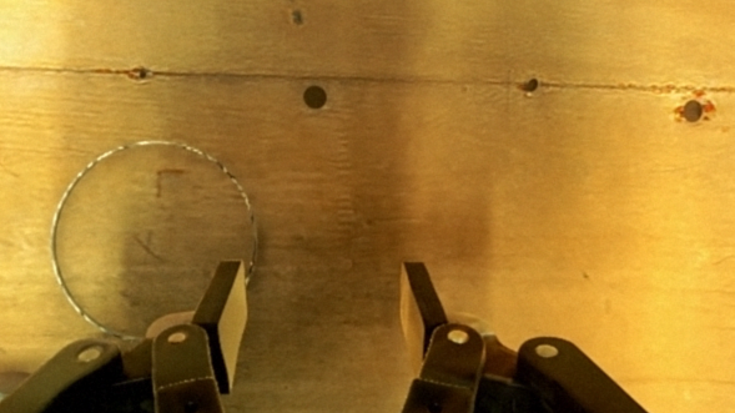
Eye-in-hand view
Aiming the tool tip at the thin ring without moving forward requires 10 centimetres to the left and 1 centimetre up.
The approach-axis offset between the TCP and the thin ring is 4 centimetres.
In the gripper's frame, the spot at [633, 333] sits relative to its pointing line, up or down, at 4 centimetres down.
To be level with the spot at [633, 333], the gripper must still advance 3 centimetres.
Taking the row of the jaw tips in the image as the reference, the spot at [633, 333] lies below it.
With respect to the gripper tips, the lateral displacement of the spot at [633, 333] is 13 centimetres to the right.
